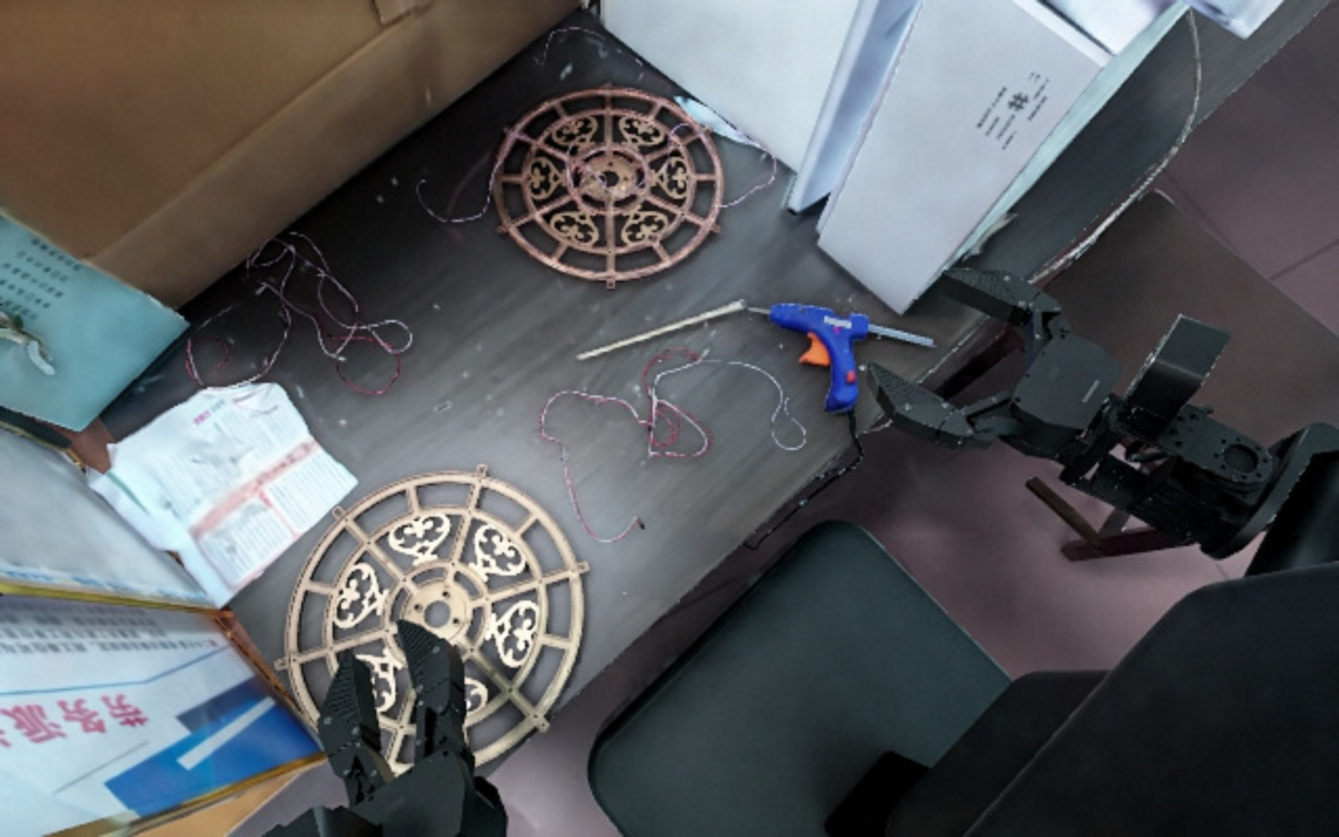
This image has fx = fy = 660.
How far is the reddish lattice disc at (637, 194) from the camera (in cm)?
76.5
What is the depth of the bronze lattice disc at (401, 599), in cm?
61.4
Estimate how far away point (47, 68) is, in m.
0.415
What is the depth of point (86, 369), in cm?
61.1
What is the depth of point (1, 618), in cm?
39.8
